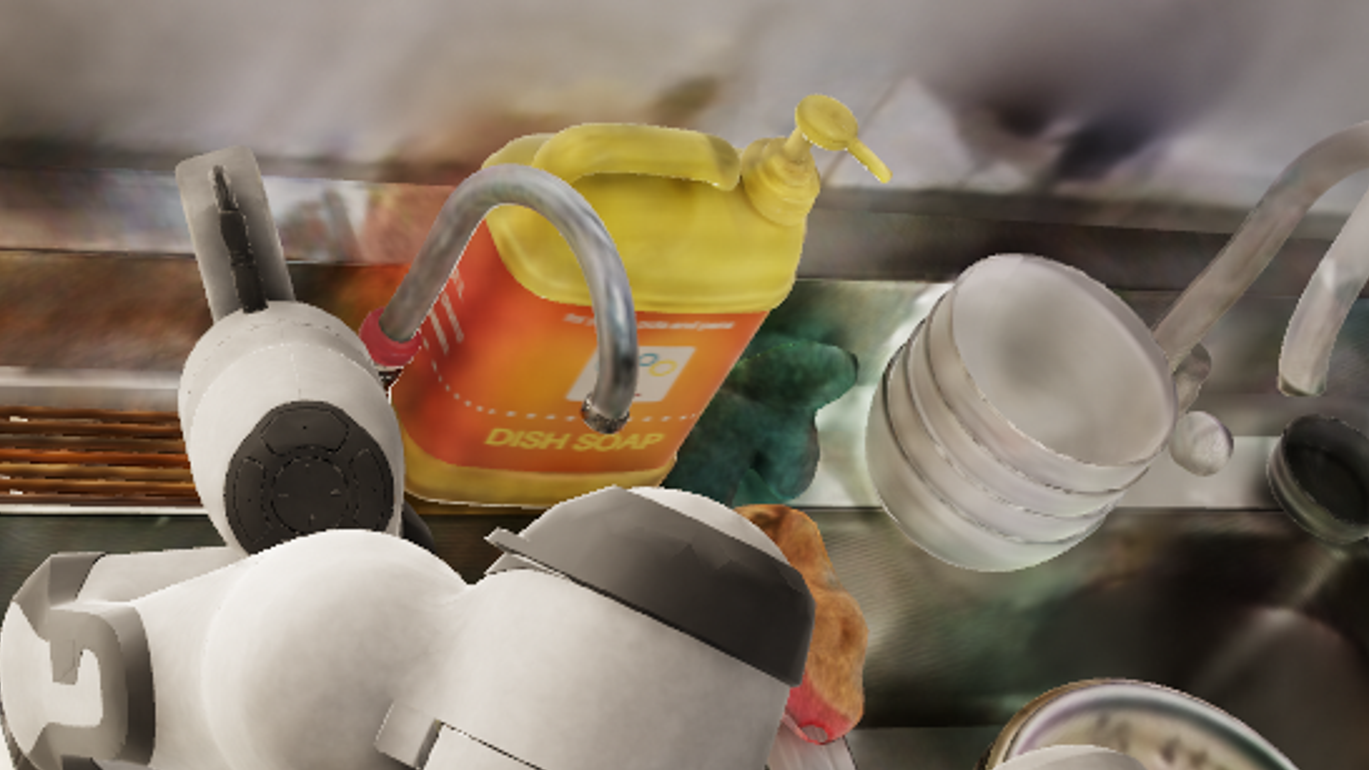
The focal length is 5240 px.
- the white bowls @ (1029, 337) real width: 0.13 m
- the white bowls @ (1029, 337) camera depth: 2.68 m
